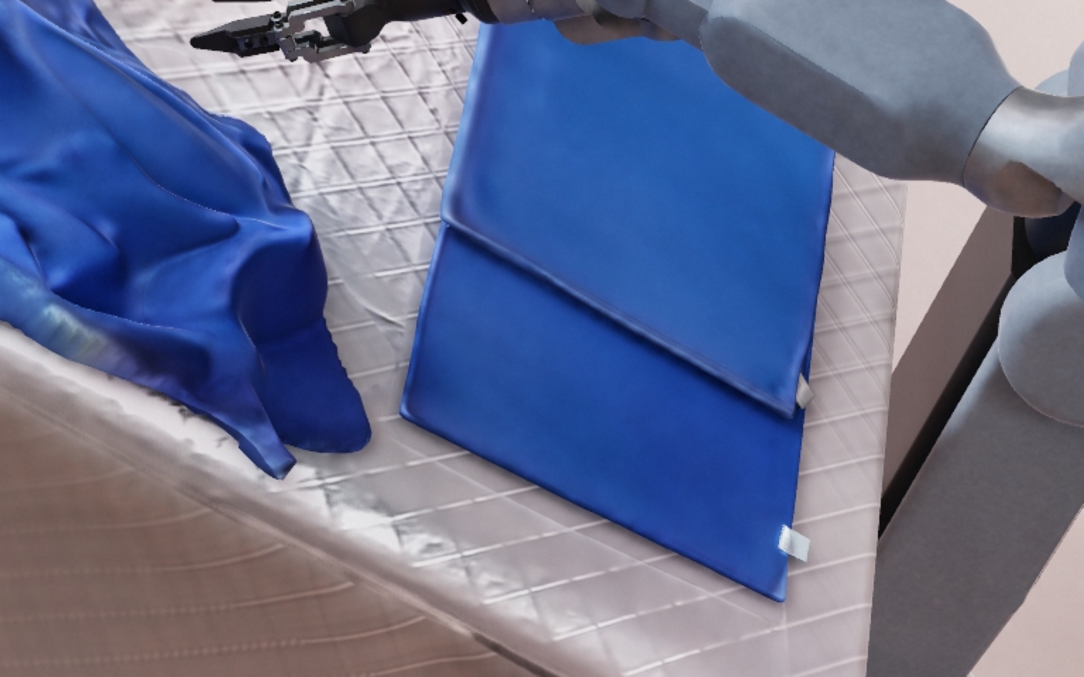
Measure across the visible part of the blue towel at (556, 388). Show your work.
Actual span: about 29.3 cm
Endpoints: (417, 317), (794, 510)
Span in the image = sqrt((794 - 417)^2 + (510 - 317)^2) = 424 px
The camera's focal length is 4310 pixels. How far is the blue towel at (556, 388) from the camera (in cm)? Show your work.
Depth = focal length * actual span / span in the image = 4310 * 29.3 / 424 = 297.8 cm
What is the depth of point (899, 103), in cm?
250.5
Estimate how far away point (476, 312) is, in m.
2.857
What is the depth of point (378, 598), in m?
2.647
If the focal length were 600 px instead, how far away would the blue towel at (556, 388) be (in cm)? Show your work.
Depth = focal length * actual span / span in the image = 600 * 29.3 / 424 = 41.5 cm
